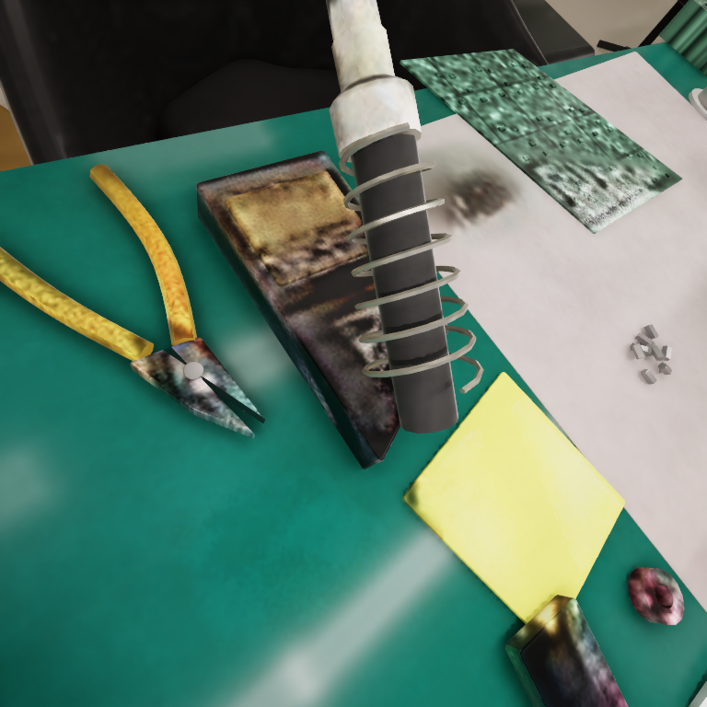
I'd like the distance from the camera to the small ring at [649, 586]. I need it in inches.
about 7.2 inches
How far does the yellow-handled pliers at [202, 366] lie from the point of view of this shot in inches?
about 6.4 inches
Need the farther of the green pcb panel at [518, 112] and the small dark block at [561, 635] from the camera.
the green pcb panel
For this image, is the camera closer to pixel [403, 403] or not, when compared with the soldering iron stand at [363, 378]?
yep
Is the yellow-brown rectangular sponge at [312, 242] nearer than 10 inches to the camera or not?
yep
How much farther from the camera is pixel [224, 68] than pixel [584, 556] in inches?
about 21.3 inches
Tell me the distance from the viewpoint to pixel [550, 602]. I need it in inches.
about 6.7 inches
